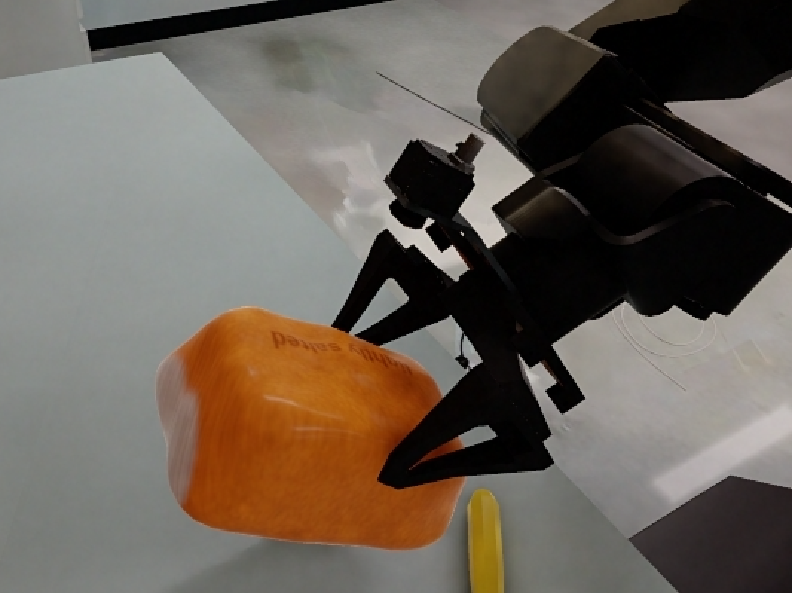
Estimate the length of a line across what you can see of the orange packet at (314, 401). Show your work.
Real size ≈ 11.1 cm
Opposite edges: (291, 542), (327, 325)
Size in pixels = √((327 − 291)² + (542 − 325)²) = 220 px
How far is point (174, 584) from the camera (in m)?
0.42
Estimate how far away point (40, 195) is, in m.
0.72
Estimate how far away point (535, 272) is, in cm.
33.1
